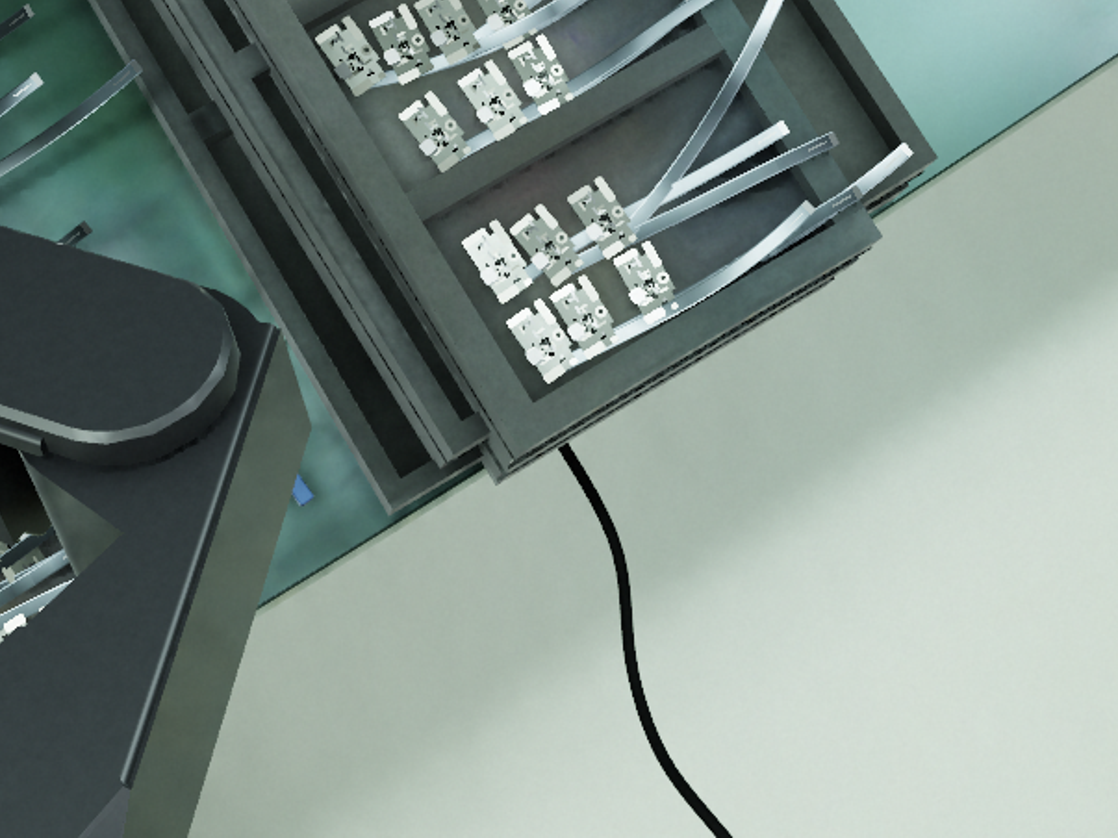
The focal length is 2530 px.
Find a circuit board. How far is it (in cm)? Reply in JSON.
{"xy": [356, 62], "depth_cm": 126.3}
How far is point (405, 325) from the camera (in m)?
1.285
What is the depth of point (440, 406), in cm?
125.5
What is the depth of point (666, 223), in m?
1.264
